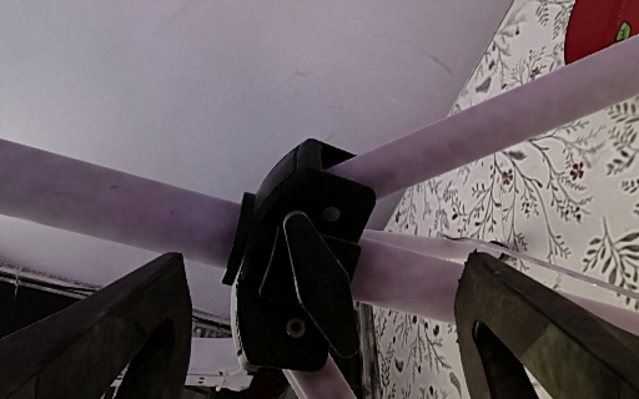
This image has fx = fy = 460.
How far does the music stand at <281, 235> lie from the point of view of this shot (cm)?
11.1 cm.
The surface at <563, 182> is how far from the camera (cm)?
36.5 cm.
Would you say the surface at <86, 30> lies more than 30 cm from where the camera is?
Yes.
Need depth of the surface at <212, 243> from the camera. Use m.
0.120 m.
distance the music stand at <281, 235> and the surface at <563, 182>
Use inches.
12.8 in.
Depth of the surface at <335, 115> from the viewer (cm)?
68.5 cm.
